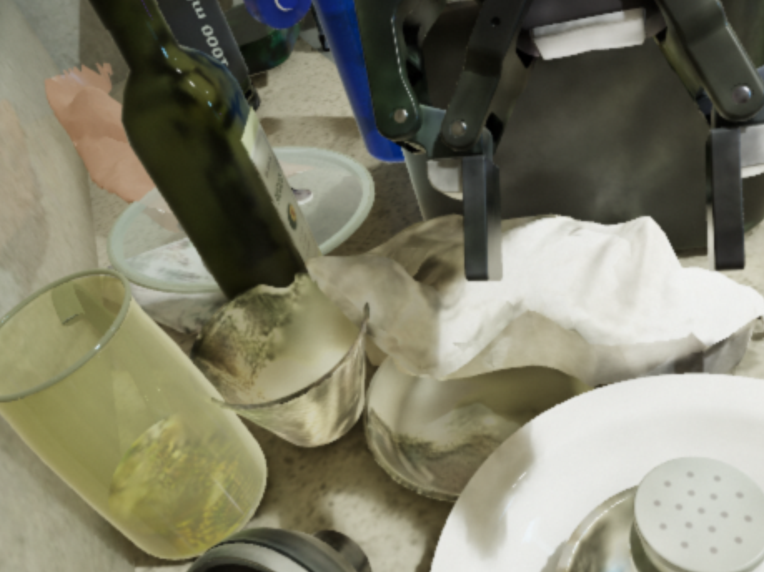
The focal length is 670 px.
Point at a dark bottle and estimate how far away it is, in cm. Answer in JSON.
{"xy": [212, 123], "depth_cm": 35.7}
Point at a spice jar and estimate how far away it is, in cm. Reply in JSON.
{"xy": [714, 507], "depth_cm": 21.0}
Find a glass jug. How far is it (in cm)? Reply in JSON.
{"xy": [207, 481], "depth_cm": 35.6}
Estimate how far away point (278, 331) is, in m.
0.441
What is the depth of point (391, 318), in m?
0.384
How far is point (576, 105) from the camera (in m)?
0.383
